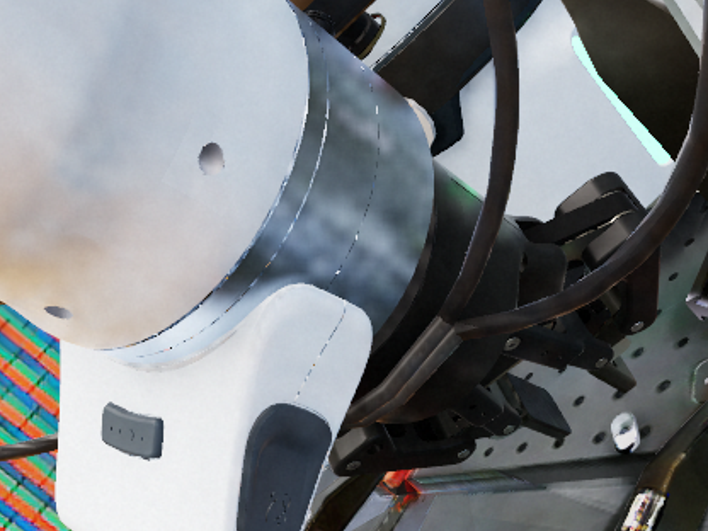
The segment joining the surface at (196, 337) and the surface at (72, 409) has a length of two inches.
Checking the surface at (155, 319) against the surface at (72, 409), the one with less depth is the surface at (155, 319).
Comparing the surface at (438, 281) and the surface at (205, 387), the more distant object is the surface at (438, 281).
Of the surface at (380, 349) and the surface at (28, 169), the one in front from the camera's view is the surface at (28, 169).
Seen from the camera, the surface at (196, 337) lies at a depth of seven inches.
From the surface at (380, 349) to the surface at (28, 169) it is four inches.
